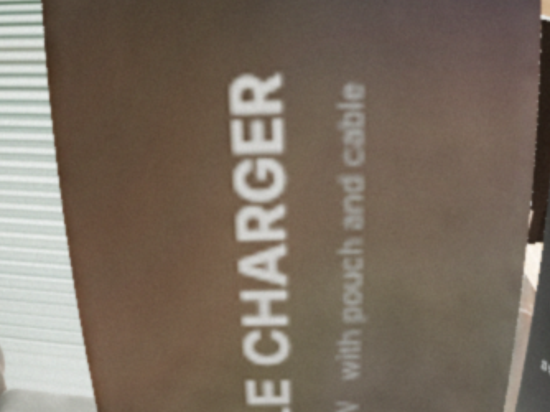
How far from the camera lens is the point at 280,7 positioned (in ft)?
0.241

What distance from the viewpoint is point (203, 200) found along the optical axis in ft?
0.262

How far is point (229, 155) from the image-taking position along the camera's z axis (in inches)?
3.08

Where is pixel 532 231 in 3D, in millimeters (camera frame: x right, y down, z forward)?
(208, 17, 490)

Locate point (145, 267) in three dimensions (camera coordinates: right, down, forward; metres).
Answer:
(-0.017, 0.008, 0.083)

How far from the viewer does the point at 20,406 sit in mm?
445

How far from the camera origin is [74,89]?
0.077 m

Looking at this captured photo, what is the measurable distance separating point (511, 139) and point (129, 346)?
5.8cm

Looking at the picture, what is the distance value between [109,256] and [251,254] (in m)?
0.019

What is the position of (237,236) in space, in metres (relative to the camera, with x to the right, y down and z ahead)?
(-0.005, 0.004, 0.081)

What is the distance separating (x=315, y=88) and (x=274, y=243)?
0.020m

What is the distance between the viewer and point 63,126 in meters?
0.078

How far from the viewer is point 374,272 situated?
8.2 cm

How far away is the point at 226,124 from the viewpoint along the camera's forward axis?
7.7 cm

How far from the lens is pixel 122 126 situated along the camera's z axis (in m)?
0.078
